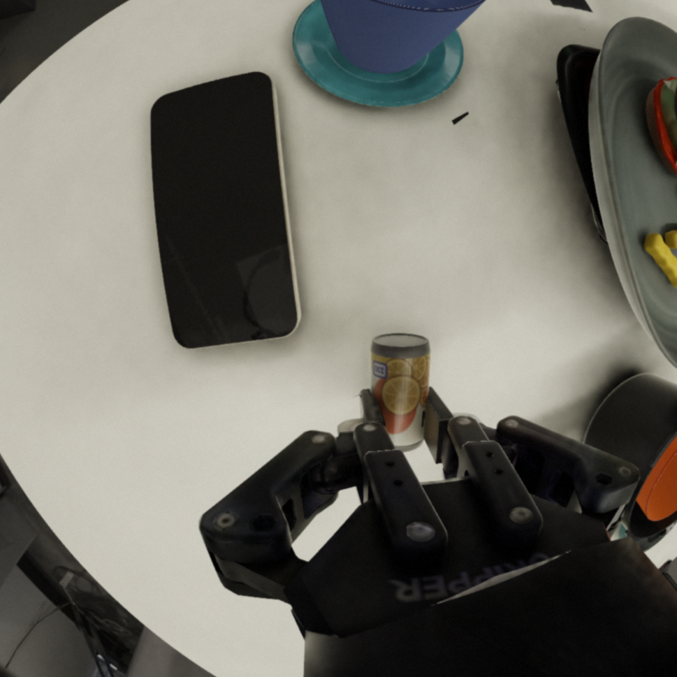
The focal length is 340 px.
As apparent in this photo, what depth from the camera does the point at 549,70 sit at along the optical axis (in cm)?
15.4

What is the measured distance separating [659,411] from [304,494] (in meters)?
0.225

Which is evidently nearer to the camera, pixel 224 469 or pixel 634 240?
pixel 634 240

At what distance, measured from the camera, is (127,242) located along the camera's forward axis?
175 mm

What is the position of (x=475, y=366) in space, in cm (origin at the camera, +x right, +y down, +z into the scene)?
(8.5, 1.7, 20.1)

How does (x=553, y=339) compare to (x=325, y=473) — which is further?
(x=553, y=339)

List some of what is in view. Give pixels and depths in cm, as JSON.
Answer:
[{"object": "small toy can", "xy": [407, 384], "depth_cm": 14.3}, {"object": "yellow stick", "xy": [657, 249], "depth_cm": 13.6}, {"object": "black smartphone", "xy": [212, 275], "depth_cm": 16.7}]

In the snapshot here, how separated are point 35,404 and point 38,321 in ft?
0.240

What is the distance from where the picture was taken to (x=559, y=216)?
179 mm

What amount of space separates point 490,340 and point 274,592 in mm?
180

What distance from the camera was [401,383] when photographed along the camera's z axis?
0.143 meters

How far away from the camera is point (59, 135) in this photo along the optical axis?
0.152 metres

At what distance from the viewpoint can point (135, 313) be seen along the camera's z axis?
18.5 cm

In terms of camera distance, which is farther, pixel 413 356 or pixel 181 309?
pixel 181 309

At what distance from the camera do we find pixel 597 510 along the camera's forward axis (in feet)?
0.234

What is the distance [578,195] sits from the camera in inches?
6.92

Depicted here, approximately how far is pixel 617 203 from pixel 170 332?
24.9 cm

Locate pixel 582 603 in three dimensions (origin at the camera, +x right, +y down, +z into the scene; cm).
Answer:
(2.9, 3.1, 2.4)
